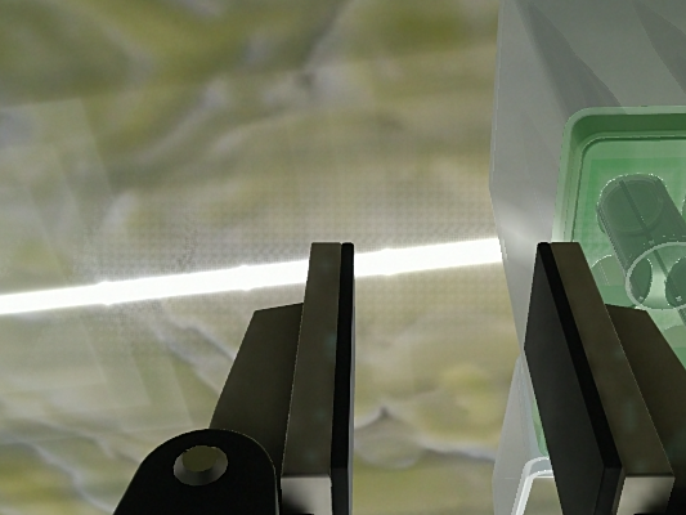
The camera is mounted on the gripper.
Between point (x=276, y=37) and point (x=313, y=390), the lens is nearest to point (x=313, y=390).
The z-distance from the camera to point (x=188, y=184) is 315 millimeters.
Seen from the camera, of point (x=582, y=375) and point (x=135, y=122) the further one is point (x=135, y=122).
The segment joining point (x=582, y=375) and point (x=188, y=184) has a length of 250 millimeters.
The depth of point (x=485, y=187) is 312 millimeters.
